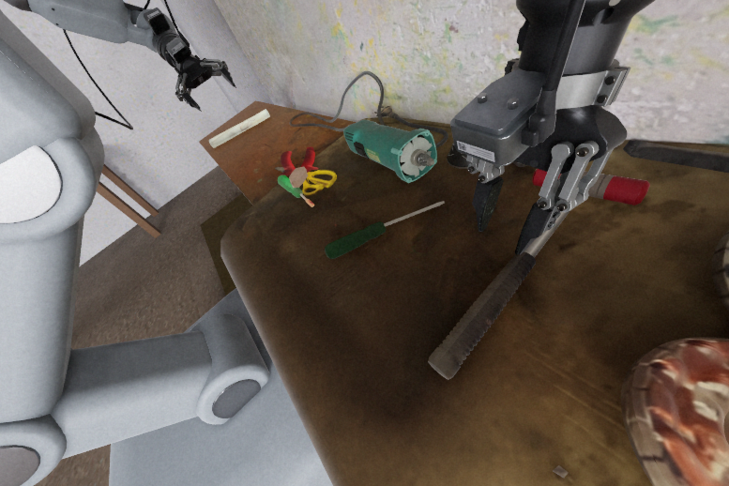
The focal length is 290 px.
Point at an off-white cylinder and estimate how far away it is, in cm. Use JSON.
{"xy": [244, 127], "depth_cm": 108.0}
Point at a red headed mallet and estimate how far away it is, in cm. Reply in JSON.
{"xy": [497, 295], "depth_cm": 27.7}
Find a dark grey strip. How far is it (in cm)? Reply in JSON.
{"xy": [671, 152], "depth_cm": 30.6}
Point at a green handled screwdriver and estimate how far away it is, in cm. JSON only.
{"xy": [333, 248], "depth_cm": 42.4}
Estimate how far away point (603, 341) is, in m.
0.240
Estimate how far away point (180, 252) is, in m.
1.788
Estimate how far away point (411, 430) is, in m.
0.257
